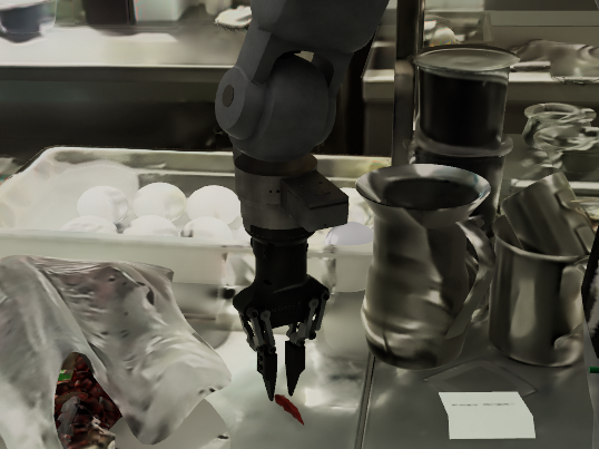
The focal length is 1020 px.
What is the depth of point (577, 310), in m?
1.070
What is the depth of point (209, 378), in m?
0.921
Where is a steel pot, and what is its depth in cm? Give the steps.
Position in the image: (425, 291)
Edges: (423, 163), (432, 368)
Span in the image = √((432 − 423)² + (368 − 163)²) = 205 px
Real span ≈ 22.2 cm
Depth = focal length × real span ÷ span in the image = 1020 × 22.2 ÷ 205 = 110.5 cm
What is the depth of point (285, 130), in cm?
85.4
